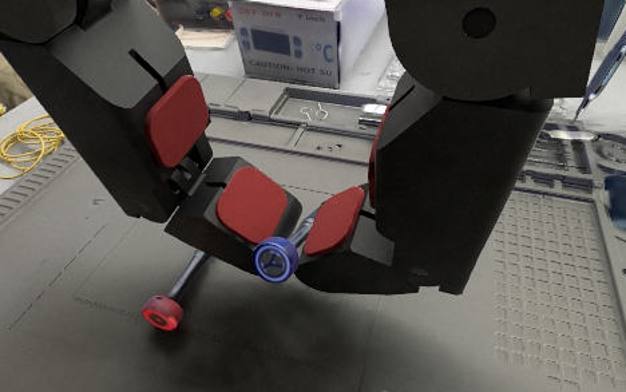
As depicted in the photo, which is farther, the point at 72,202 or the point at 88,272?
the point at 72,202

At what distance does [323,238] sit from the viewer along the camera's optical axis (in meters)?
0.167

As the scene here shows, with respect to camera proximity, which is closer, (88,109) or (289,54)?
(88,109)

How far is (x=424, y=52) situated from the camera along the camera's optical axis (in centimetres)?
7.8

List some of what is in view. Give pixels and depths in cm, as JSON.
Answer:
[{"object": "blue capped screwdriver", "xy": [276, 262], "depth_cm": 16.6}, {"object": "red capped screwdriver", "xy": [159, 312], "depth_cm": 20.5}]

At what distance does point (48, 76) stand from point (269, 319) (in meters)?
0.149

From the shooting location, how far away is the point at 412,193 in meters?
0.111

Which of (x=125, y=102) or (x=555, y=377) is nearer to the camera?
(x=125, y=102)

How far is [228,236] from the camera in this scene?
17.6cm

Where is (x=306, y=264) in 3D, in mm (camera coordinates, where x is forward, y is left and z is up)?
(172, 2, -30)

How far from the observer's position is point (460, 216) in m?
0.112

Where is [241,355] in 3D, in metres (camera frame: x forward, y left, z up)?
(0.205, 0.036, -0.082)

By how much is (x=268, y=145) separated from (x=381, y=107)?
0.341 ft

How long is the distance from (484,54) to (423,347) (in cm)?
16.5

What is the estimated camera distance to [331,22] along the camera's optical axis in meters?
0.343

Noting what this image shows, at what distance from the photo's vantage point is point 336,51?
36.0cm

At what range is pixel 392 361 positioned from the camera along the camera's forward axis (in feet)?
0.637

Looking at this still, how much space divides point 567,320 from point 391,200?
0.155 meters
